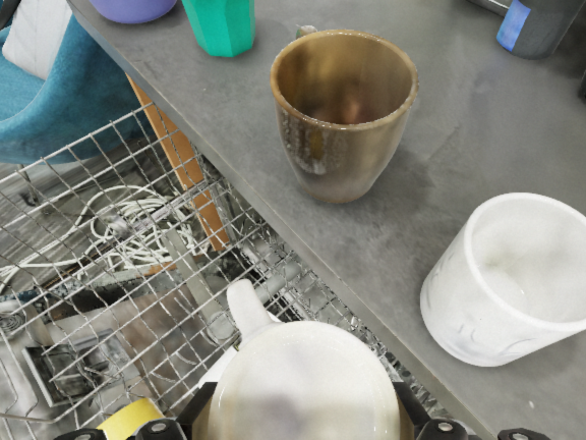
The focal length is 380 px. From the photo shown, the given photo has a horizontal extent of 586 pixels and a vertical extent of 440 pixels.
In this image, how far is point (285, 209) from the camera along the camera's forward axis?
32.5 cm

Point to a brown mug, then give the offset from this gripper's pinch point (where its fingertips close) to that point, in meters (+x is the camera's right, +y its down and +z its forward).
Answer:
[329, 102], offset (0.026, -0.176, 0.164)

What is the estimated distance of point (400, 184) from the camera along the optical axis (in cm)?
33.3

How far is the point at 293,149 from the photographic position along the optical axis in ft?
0.875

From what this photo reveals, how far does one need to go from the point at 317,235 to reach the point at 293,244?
0.034 metres

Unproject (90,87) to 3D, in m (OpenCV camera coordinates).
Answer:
(-0.404, -0.266, 0.785)

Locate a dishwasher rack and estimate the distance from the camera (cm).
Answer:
(221,323), 55.9 cm

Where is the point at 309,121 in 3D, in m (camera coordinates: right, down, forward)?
(0.011, -0.060, 0.230)

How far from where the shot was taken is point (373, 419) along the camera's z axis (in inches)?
4.89

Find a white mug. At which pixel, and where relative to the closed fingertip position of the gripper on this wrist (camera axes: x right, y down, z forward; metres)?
[536,292], offset (0.164, -0.025, 0.094)

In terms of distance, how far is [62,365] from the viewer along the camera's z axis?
56.2cm

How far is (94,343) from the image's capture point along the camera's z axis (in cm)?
62.8

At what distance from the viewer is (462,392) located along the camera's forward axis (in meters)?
0.246

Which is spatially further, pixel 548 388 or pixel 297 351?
pixel 548 388

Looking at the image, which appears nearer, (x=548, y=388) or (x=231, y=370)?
(x=231, y=370)

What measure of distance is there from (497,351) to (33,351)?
0.594m

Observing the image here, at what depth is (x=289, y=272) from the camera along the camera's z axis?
23.36 inches

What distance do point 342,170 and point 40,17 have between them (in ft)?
3.781

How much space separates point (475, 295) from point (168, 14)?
1.563 ft

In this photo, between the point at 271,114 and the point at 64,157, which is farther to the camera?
the point at 64,157
